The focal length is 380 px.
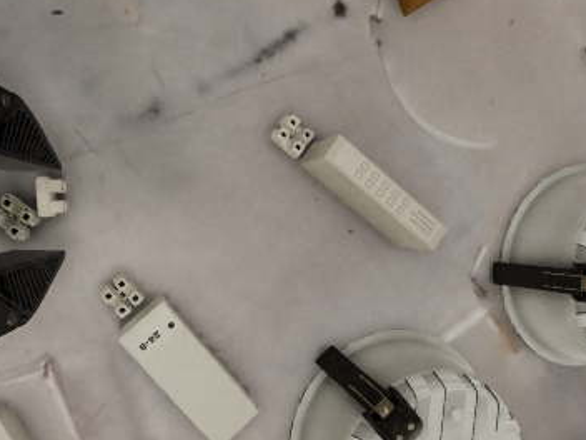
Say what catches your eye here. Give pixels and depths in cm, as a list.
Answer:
- loose terminal block [12,230]: 18.5 cm
- white wire connector clip [49,207]: 18.8 cm
- led driver [213,402]: 23.1 cm

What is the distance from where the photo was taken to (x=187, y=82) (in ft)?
0.777

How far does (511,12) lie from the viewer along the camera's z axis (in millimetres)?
339

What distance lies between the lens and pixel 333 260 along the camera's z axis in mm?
283

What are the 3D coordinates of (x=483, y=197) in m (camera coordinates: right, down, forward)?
(0.137, -0.017, 0.334)

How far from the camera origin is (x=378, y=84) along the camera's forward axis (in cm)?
29.4

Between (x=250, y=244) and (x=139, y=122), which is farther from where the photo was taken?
(x=250, y=244)

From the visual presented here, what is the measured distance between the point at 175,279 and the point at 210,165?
77mm

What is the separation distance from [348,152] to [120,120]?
140 mm

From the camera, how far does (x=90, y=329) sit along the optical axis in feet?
0.706

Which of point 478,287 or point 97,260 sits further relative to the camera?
point 478,287

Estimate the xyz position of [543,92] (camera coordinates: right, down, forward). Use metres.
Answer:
(0.186, -0.099, 0.354)

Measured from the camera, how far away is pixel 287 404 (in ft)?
0.891

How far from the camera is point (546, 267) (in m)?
0.311

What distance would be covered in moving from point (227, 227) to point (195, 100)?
3.32 inches

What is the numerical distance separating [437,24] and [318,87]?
0.106 metres

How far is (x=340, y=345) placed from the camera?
0.287 metres

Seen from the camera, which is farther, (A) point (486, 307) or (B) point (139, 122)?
(A) point (486, 307)
